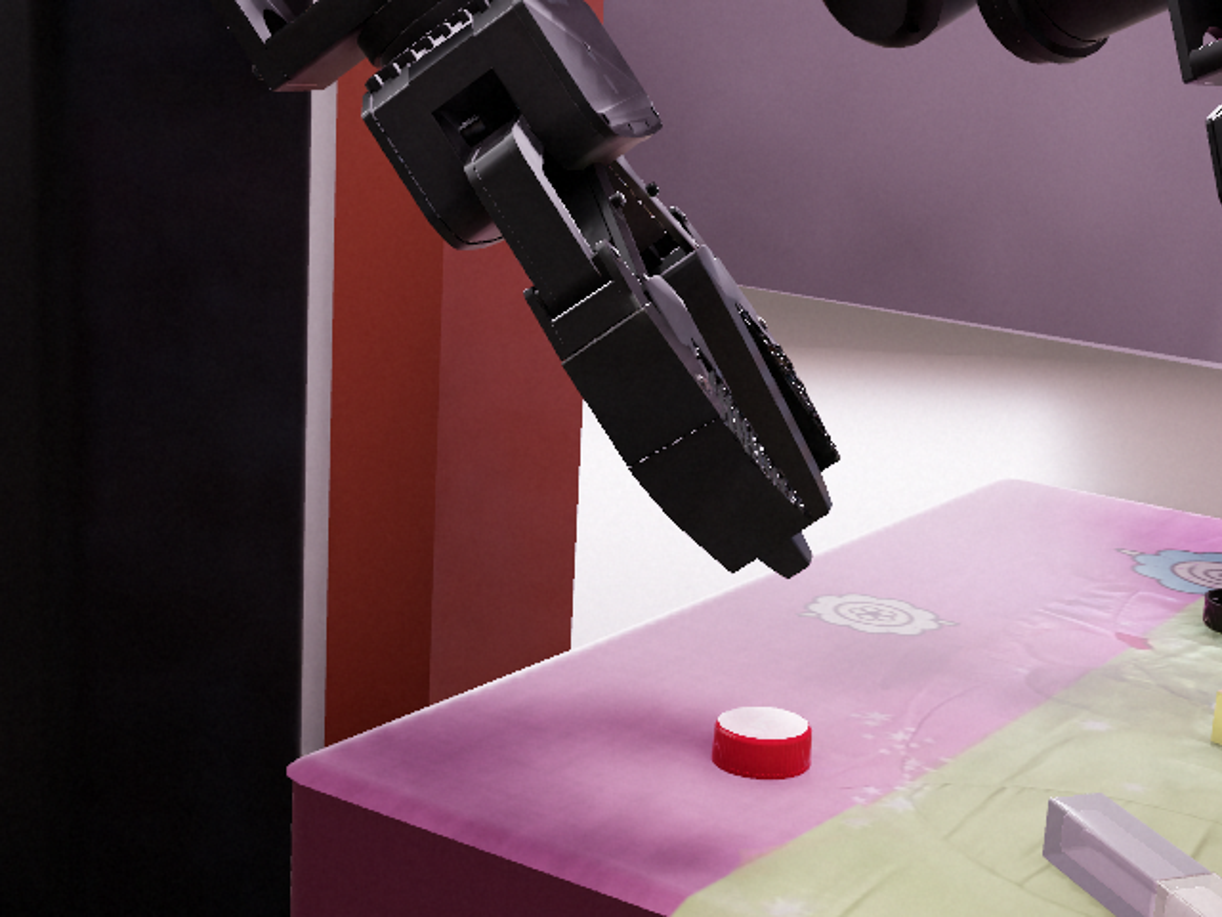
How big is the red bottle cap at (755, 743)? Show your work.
Actual span: about 3.0 cm
Opposite edges: (712, 743), (811, 743)
Apparent span = 811 - 712 = 99 px
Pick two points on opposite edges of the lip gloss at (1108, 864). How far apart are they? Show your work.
Actual span: about 2.4 cm
Opposite edges: (1088, 892), (1139, 821)
Apparent span = sqrt((1139 - 1088)^2 + (892 - 821)^2) = 87 px
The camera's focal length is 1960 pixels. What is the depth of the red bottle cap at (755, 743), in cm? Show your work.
Distance = focal length * actual span / apparent span = 1960 * 3.0 / 99 = 59.4 cm
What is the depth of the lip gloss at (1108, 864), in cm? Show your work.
Distance = focal length * actual span / apparent span = 1960 * 2.4 / 87 = 54.1 cm
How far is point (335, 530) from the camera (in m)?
1.275
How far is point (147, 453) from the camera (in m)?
0.842
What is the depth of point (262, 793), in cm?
94.1
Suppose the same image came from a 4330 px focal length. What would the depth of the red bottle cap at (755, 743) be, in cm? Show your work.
Distance = focal length * actual span / apparent span = 4330 * 3.0 / 99 = 131.2 cm
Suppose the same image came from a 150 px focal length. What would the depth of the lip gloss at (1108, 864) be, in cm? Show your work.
Distance = focal length * actual span / apparent span = 150 * 2.4 / 87 = 4.1 cm
